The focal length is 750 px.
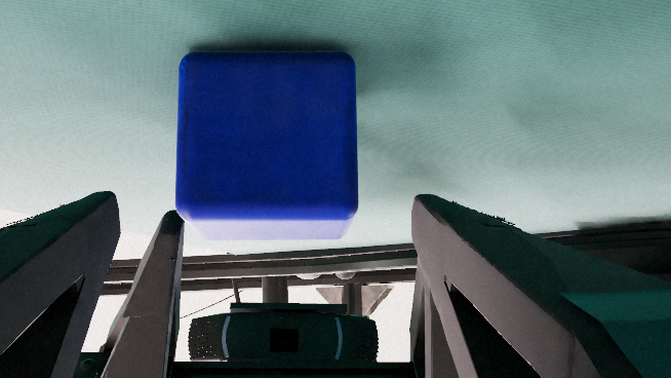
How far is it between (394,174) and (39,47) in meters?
0.173

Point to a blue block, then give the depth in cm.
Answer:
(303, 153), 16.5 cm

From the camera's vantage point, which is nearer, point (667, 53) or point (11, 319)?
point (11, 319)

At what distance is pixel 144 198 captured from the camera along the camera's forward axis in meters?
0.360

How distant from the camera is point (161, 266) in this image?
20.2 centimetres

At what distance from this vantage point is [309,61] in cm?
16.9

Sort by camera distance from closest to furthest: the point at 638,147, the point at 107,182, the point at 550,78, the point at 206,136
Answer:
the point at 206,136 → the point at 550,78 → the point at 638,147 → the point at 107,182

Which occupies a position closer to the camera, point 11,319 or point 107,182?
point 11,319

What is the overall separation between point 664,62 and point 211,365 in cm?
17.0

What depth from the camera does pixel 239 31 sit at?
16.2cm

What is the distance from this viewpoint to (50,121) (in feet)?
0.746

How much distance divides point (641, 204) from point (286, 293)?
0.338m

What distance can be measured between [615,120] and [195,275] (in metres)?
0.457

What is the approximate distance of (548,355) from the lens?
99mm

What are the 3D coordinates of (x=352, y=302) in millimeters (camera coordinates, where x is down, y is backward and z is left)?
(113, -747, -17)

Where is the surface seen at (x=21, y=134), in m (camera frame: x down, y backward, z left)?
(-0.018, -0.241, 0.102)

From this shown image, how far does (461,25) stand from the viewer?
0.161 meters

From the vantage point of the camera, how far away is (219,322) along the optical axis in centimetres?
35.6
